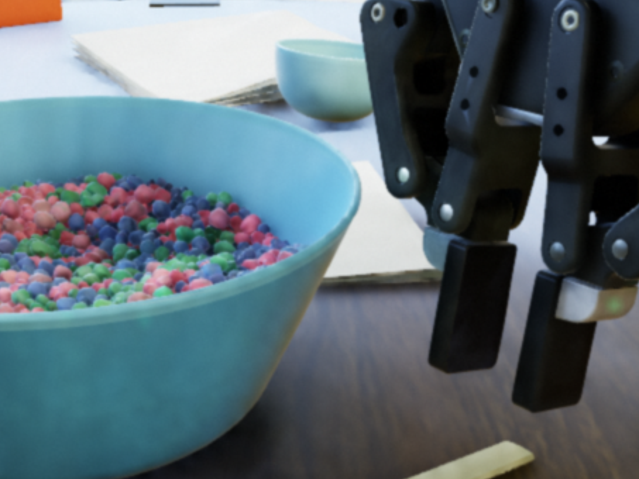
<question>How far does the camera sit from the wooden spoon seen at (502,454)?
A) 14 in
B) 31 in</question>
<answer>A</answer>
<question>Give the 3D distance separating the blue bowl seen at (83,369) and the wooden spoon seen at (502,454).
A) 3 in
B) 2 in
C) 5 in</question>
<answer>C</answer>
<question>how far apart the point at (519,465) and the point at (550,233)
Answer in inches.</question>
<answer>3 in</answer>
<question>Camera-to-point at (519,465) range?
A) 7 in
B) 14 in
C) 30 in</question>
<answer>B</answer>
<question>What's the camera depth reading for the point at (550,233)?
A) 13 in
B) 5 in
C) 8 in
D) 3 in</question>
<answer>A</answer>
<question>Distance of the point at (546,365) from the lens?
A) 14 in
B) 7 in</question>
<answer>A</answer>
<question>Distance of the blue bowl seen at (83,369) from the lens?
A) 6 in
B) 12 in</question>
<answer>B</answer>
